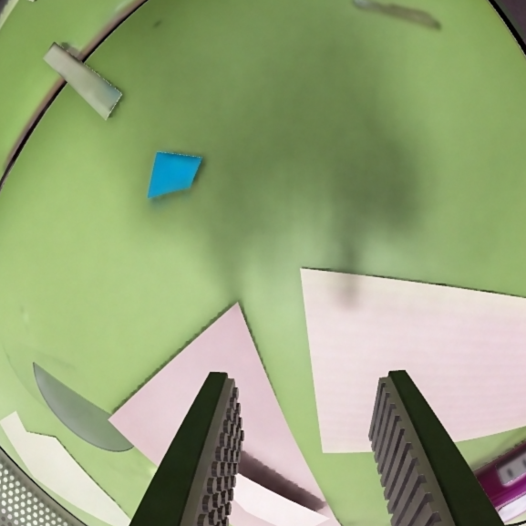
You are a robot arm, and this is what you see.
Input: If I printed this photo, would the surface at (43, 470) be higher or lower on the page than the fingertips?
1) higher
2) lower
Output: 2
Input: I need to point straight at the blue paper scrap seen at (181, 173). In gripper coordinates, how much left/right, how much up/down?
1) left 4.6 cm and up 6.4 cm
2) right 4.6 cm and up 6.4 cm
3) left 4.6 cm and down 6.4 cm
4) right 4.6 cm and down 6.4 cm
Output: 1
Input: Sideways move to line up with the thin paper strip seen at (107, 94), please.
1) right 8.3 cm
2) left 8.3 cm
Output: 2
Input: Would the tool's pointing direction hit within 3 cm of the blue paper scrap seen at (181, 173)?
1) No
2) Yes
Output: 1
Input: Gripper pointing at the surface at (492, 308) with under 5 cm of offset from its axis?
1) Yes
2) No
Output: 2
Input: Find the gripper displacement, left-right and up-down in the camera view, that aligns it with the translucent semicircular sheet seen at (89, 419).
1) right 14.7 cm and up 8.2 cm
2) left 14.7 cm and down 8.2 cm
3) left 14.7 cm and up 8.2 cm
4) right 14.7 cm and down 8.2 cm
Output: 2
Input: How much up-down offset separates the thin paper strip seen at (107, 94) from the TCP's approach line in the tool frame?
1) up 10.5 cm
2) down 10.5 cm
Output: 1
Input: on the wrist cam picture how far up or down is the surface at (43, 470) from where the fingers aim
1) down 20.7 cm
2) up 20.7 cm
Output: 1
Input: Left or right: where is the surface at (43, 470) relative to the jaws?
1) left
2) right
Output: 1
